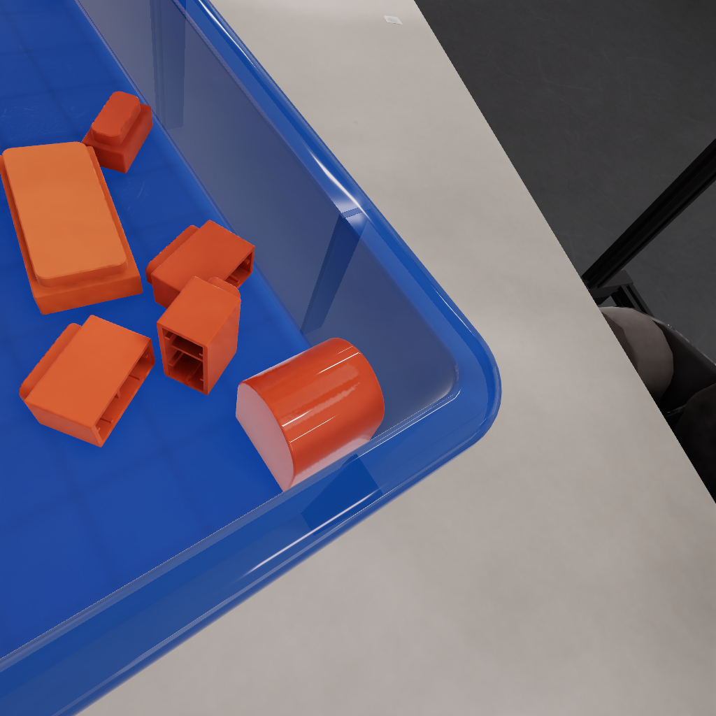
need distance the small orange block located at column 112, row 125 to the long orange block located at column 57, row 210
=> 4.7cm
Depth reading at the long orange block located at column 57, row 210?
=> 17.0cm
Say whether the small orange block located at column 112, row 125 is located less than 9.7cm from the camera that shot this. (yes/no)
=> no
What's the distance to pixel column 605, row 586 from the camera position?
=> 17.2cm
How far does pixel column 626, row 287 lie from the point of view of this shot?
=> 124.8cm
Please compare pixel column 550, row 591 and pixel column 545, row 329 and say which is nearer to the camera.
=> pixel column 550, row 591
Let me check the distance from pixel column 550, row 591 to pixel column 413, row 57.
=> 28.6cm
